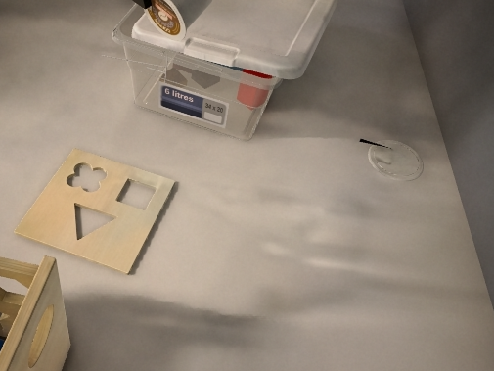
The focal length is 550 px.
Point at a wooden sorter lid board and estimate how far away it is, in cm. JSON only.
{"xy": [60, 200], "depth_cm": 59.7}
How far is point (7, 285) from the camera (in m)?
0.53
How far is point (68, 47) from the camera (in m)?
0.78
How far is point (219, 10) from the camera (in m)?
0.67
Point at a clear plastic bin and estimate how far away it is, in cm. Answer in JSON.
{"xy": [208, 94], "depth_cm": 65.0}
